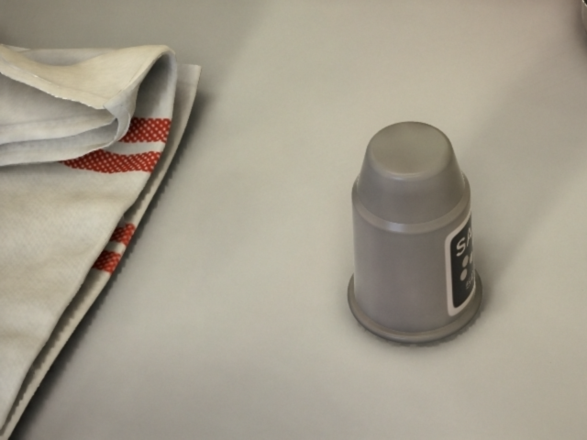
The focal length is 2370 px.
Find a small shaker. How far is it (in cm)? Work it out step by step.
Position in the image: (393, 294)
Edges: (415, 122), (415, 344)
Apparent span = 344 - 122 = 222 px
Actual span: about 7.8 cm
Distance from the camera = focal length * actual span / apparent span = 2370 * 7.8 / 222 = 83.3 cm
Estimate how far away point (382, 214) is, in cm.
76.9
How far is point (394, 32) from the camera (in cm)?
92.0
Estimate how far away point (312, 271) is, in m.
0.830
